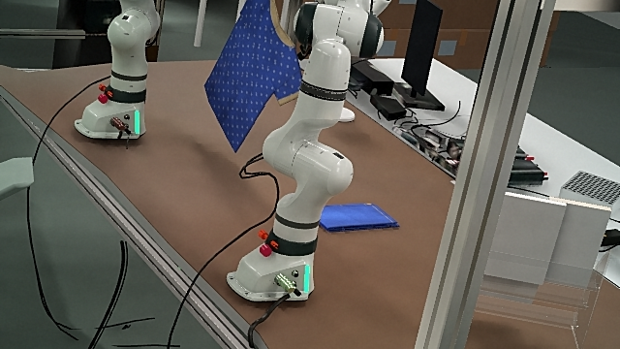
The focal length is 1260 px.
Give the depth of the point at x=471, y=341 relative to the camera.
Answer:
10.2 feet
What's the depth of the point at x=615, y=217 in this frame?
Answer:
13.5 feet
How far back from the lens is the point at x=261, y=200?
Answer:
12.2 feet
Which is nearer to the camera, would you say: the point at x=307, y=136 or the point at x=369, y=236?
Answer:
The point at x=307, y=136
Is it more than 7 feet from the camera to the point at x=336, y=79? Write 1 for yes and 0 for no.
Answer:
1
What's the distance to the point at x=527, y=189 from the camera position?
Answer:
13.8 feet
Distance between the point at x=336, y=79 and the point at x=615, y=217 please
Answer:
5.0 feet
